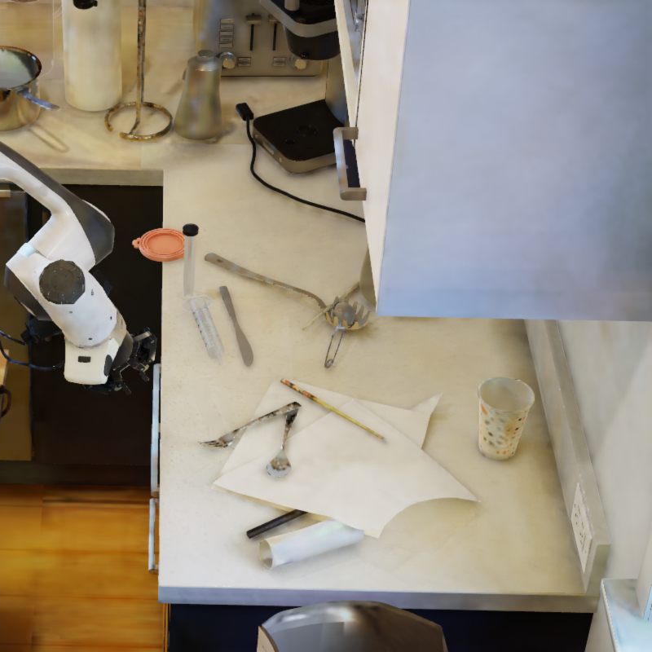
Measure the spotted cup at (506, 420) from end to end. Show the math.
Actual size ≈ 13.1 cm
Opposite edges: (506, 376), (506, 458)
Size in the image = 458 − 376 = 82 px
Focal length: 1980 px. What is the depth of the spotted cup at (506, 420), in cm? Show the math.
Depth = focal length × actual size ÷ size in the image = 1980 × 13.1 ÷ 82 = 316.3 cm
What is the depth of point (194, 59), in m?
3.81
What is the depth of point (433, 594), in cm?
291.8
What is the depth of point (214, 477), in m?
3.11
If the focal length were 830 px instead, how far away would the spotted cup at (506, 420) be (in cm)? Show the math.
Depth = focal length × actual size ÷ size in the image = 830 × 13.1 ÷ 82 = 132.6 cm
